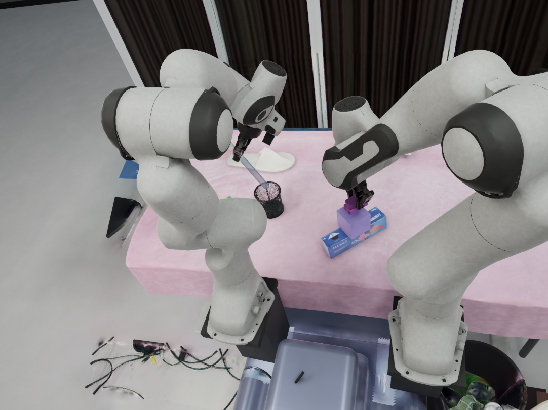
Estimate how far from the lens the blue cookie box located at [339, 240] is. Approx. 3.9 feet
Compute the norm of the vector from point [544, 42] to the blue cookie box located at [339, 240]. Approx. 3.2 feet
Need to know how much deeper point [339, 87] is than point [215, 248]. Approx. 2.6 feet
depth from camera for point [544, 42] Approx. 4.5 feet
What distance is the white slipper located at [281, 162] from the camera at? Approx. 5.0 feet
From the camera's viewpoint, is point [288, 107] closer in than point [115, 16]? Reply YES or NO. NO
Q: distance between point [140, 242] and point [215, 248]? Approx. 1.7 feet
